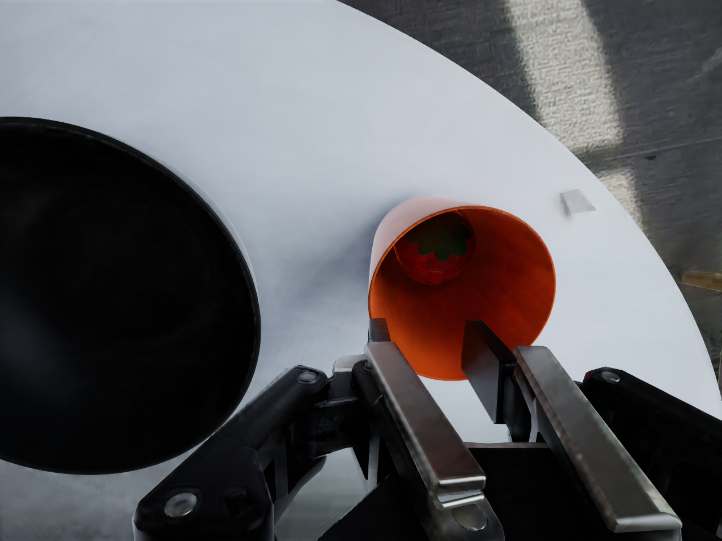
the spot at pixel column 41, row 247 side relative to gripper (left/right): left
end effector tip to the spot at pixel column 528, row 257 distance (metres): 0.064
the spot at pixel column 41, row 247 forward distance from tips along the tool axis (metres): 0.084
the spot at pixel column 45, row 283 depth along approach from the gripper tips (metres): 0.084
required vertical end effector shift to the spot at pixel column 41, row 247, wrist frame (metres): 0.015 up
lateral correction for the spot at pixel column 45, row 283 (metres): 0.200 to the left
